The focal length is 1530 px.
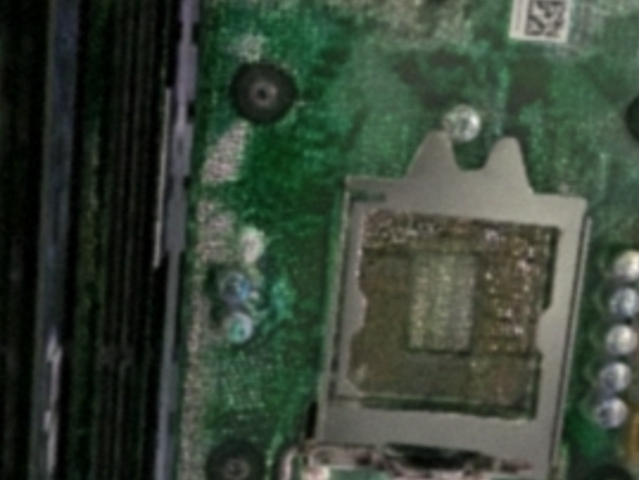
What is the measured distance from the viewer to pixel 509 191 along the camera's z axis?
0.294 metres

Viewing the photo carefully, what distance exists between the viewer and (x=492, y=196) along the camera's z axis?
0.965 feet

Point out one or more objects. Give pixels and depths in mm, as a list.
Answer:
- dark memory module (186,67): 260 mm

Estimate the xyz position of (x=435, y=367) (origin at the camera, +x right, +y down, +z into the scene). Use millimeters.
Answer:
(23, 25, 302)

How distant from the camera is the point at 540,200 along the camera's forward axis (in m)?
0.294

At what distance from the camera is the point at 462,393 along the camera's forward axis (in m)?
0.304

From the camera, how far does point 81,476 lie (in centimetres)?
30.4

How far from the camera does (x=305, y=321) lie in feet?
0.989

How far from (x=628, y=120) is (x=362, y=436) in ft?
0.262

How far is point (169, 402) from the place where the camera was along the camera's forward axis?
0.912ft

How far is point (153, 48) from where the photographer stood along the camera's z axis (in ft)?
0.926

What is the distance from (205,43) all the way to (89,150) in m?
0.030

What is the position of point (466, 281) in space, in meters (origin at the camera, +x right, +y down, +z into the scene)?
(0.029, 0.008, 0.303)
